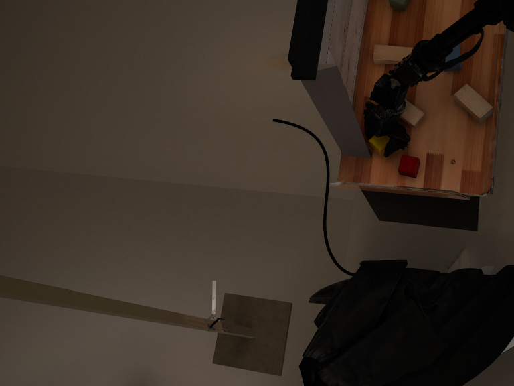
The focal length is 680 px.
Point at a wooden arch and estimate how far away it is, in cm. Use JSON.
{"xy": [471, 98], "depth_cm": 114.3}
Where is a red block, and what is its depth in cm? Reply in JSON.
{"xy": [409, 165], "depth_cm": 114.5}
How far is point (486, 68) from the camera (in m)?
1.179
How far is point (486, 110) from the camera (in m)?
1.130
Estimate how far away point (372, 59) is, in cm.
124.4
